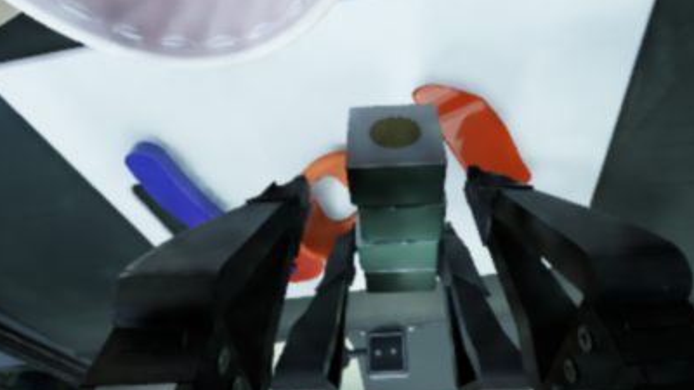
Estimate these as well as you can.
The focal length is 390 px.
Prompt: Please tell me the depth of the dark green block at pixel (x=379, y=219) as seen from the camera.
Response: 0.156 m.

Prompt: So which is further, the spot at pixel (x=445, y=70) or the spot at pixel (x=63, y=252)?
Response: The spot at pixel (x=63, y=252).

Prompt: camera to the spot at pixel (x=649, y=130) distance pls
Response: 0.245 m.

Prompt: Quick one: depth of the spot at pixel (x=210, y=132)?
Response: 0.260 m.

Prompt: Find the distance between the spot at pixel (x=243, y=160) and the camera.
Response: 0.276 m.

